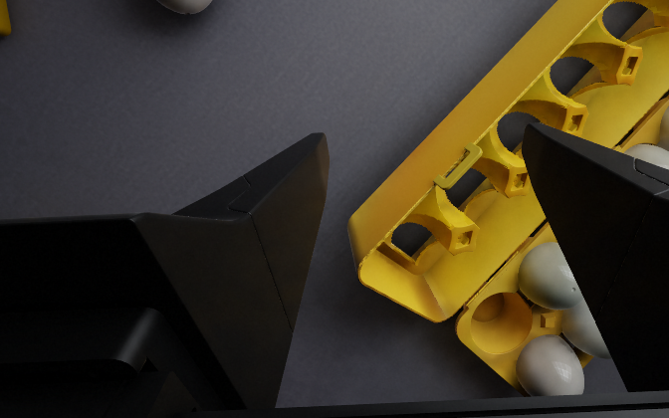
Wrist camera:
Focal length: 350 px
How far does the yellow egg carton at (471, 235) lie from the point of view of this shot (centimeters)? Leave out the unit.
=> 18
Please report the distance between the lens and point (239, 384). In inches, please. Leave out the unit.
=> 3
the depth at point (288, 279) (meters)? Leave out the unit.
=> 0.09
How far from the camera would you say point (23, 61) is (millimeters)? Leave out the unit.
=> 222
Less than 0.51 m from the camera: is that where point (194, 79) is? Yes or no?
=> yes
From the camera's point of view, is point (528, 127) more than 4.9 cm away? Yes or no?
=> yes
